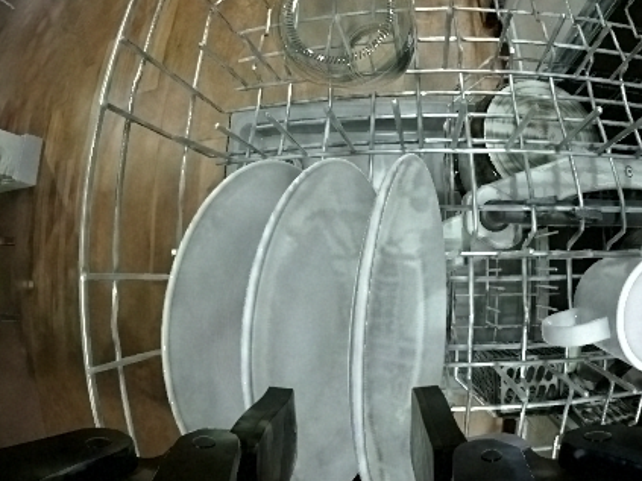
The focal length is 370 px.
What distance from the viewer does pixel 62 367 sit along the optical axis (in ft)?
3.712

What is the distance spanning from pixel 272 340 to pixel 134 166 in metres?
1.145

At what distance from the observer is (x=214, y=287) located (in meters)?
0.176

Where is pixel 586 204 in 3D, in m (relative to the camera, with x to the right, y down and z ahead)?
(0.216, -0.032, 0.243)

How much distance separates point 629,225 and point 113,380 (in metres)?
1.373

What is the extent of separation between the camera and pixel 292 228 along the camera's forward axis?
0.548 feet

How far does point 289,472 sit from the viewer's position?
0.079 metres

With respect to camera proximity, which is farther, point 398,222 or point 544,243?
point 544,243

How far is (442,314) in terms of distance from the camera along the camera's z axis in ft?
0.930

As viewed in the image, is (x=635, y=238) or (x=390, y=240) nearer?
(x=390, y=240)

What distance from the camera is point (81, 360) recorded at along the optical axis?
1.104 meters

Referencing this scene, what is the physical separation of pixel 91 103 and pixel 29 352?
106.4cm

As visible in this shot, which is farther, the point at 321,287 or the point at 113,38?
the point at 113,38

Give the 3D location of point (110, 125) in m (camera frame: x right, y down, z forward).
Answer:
(-0.772, -0.414, 1.139)

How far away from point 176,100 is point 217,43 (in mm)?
230

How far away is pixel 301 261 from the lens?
18.2 cm

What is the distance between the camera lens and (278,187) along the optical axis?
22.1 centimetres
